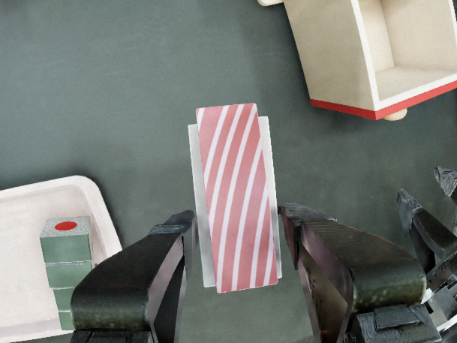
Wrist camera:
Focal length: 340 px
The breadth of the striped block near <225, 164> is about 2.5 cm.
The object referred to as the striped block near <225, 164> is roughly 7.5 cm long.
